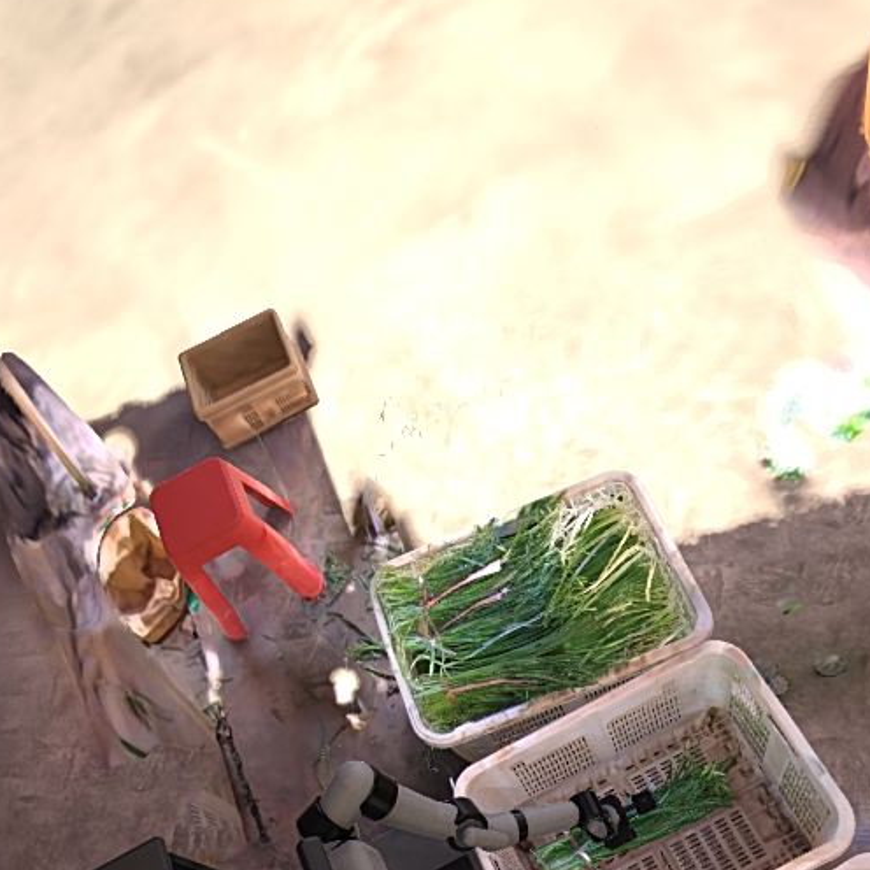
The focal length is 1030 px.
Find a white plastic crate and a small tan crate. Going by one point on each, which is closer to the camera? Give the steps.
White plastic crate: pixel (481, 744), depth ≈ 237.0 cm
Small tan crate: pixel (279, 383), depth ≈ 309.5 cm
Compare the depths: 237.0 < 309.5
Closer: white plastic crate
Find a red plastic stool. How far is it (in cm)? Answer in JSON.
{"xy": [214, 500], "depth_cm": 264.2}
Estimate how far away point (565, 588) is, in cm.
226.1
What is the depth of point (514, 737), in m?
2.39
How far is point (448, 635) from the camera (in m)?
2.37
